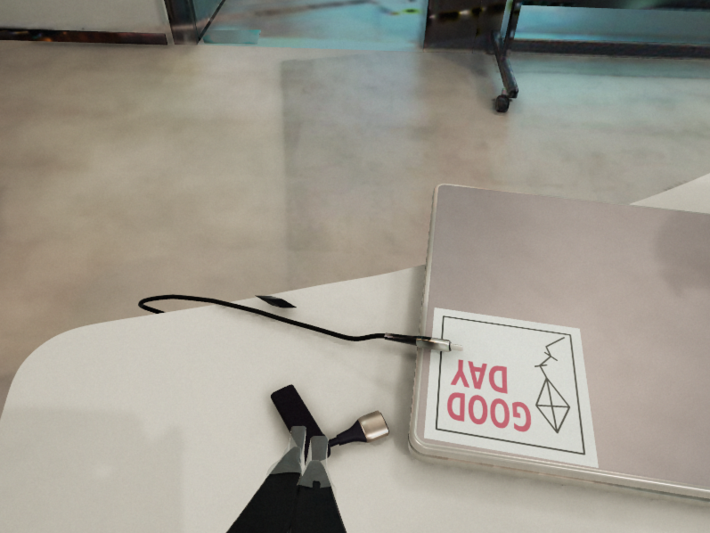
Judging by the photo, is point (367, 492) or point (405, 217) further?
point (405, 217)

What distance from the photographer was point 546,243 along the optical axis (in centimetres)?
37.8

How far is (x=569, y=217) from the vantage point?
0.398 m

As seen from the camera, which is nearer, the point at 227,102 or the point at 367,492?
the point at 367,492

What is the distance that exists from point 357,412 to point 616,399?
147 mm

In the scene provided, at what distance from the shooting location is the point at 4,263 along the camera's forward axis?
4.389 feet

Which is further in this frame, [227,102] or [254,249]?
[227,102]

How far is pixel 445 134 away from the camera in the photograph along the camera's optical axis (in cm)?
177.8

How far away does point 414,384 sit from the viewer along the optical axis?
0.299 metres

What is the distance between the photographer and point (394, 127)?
180.4 centimetres

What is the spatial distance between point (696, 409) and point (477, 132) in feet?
5.296

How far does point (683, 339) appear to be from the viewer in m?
0.320

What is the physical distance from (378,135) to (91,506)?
161.4 cm

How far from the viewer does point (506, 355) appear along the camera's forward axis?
12.24 inches

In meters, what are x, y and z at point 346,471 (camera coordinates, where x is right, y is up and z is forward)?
(-0.004, -0.111, 0.285)

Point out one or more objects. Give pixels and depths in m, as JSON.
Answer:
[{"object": "charging cable", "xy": [439, 344], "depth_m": 0.302}]

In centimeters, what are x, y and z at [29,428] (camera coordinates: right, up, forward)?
(-18.4, -9.1, 30.2)

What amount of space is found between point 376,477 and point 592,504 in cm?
11.5
